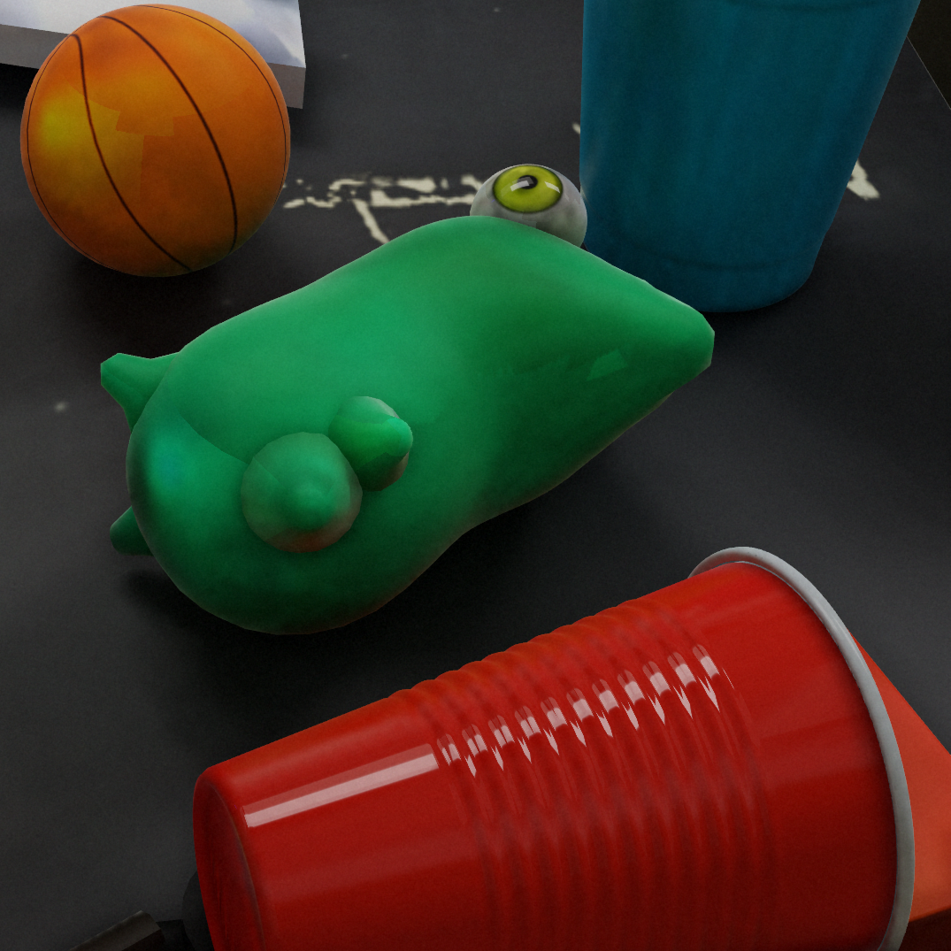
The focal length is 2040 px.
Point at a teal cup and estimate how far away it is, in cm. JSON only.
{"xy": [750, 63], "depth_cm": 44.3}
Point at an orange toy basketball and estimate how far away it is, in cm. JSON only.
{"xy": [102, 153], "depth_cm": 44.8}
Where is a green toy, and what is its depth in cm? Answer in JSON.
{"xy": [426, 443], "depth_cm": 38.0}
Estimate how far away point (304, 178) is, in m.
0.53
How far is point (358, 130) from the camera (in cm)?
54.4
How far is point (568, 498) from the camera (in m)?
0.45
